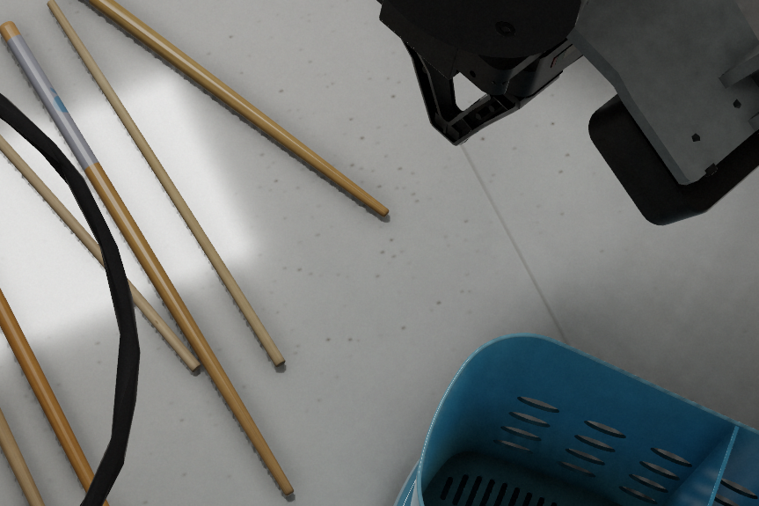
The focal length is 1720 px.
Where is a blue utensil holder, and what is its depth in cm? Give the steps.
Location: (475, 414)
Opposite edges: (431, 419), (733, 419)
Span in the image = 733 − 431 = 302 px
Actual span ≈ 10.1 cm
Depth = focal length × actual span / span in the image = 1720 × 10.1 / 302 = 57.5 cm
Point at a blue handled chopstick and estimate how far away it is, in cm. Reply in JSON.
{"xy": [72, 450], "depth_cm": 68.1}
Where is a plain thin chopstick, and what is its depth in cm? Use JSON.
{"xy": [193, 227], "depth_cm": 72.6}
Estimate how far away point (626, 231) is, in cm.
74.4
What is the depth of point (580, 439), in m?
0.636
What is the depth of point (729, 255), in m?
0.743
